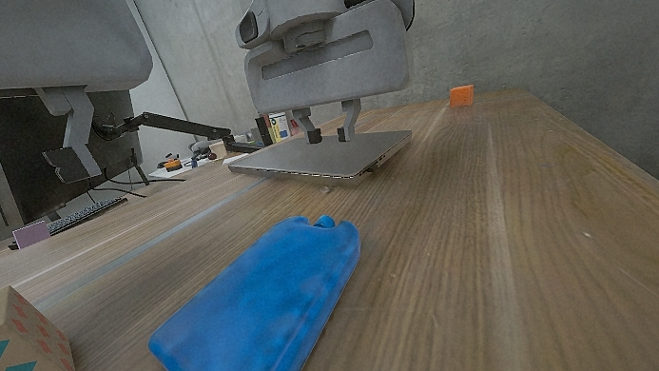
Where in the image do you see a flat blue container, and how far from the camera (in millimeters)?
(300, 290), 130 millimeters

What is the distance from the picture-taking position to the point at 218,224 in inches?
10.91

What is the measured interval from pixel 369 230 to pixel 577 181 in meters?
0.21

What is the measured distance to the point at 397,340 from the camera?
11.5 centimetres

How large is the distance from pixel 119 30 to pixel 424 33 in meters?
1.04

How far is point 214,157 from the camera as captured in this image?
4.488ft

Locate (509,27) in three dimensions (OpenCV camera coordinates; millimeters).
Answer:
(621, -553, 721)

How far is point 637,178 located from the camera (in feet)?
0.63

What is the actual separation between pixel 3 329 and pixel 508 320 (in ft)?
0.83

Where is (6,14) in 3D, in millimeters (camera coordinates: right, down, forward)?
(-136, -72, 85)

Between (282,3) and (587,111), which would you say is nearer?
(282,3)

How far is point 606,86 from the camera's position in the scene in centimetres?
67.4

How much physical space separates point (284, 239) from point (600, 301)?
19.1cm

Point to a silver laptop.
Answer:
(323, 163)

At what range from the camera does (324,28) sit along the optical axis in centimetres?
19.9

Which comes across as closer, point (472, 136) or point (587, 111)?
point (472, 136)

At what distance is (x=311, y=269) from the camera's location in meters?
0.14

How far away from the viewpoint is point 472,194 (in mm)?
221

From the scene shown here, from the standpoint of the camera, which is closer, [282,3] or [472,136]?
[282,3]
